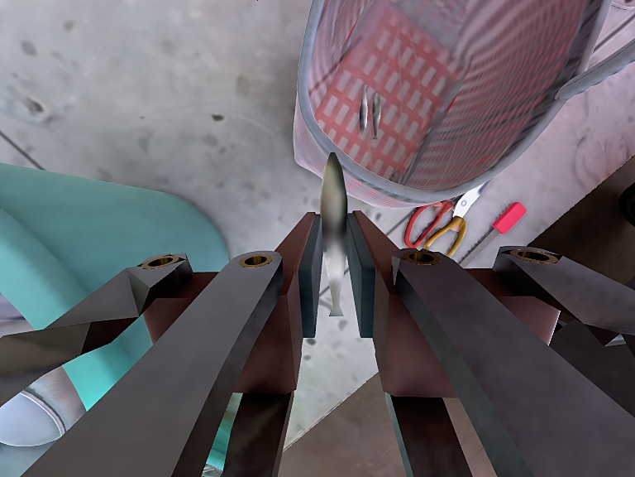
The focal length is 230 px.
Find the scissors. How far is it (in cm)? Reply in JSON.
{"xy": [460, 224], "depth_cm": 40.2}
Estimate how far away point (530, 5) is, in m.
0.243
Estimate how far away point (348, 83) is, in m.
0.344
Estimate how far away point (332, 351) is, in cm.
44.6
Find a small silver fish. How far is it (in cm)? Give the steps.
Position in the image: (334, 242)
Edges: (334, 152), (334, 316)
Apparent size = 316 - 152 = 164 px
True size ≈ 7.9 cm
Depth = focal length × true size / apparent size = 230 × 7.9 / 164 = 11.1 cm
